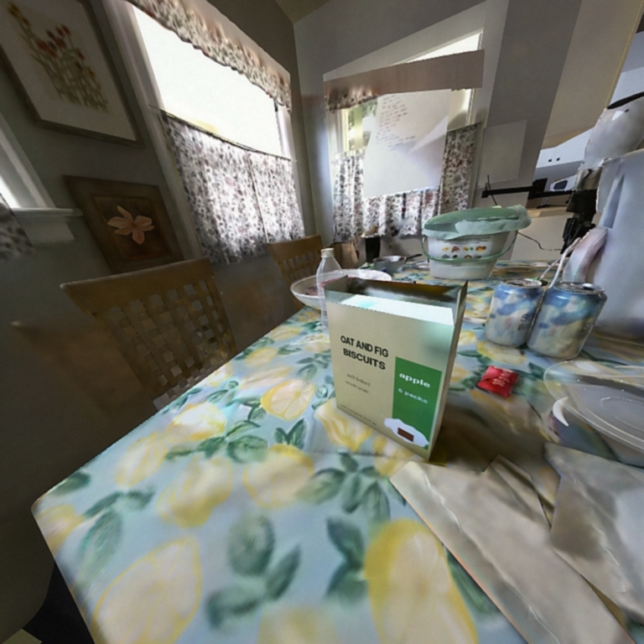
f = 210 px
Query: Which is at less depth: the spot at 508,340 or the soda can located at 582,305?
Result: In the depth comparison of the spot at 508,340 and the soda can located at 582,305, the closer one is the soda can located at 582,305.
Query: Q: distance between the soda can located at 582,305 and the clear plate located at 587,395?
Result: Taking depth into account, the soda can located at 582,305 and the clear plate located at 587,395 are 130 millimeters apart.
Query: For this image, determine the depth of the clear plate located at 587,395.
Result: The camera is separated from the clear plate located at 587,395 by 283 millimeters.
